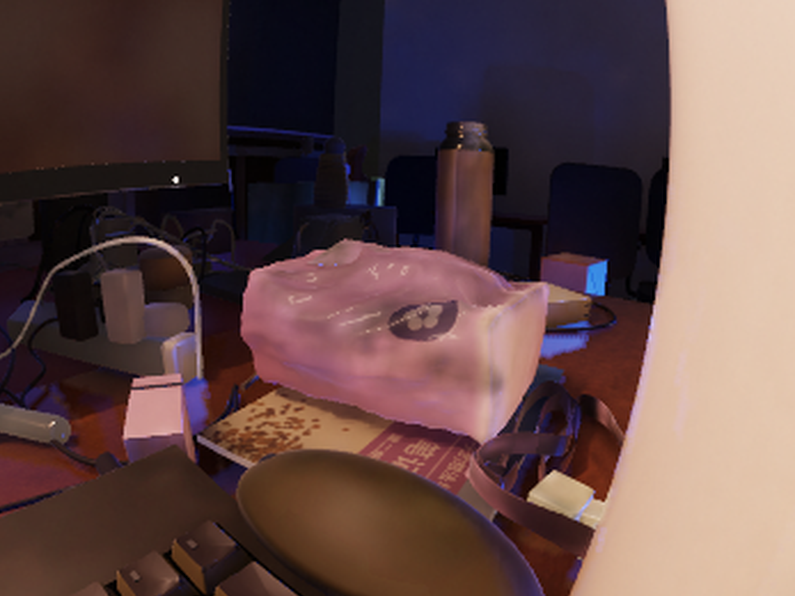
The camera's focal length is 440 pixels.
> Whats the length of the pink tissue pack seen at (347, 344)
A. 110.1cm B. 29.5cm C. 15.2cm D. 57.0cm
C. 15.2cm
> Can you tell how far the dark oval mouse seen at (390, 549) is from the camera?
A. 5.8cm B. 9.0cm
B. 9.0cm
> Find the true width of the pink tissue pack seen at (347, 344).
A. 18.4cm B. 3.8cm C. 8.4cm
C. 8.4cm
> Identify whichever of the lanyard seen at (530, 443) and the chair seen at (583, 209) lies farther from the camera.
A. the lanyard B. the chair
B. the chair
